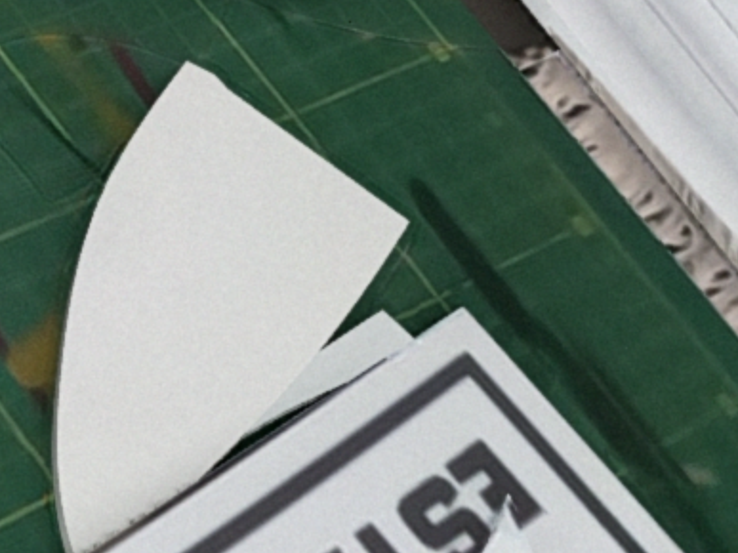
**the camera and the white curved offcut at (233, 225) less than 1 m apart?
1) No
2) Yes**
2

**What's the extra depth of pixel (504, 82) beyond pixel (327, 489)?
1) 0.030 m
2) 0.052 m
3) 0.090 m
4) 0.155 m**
3

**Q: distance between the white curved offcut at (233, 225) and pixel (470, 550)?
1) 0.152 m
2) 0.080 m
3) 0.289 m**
2

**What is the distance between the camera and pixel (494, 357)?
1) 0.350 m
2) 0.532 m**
2

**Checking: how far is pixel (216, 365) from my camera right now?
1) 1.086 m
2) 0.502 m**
2

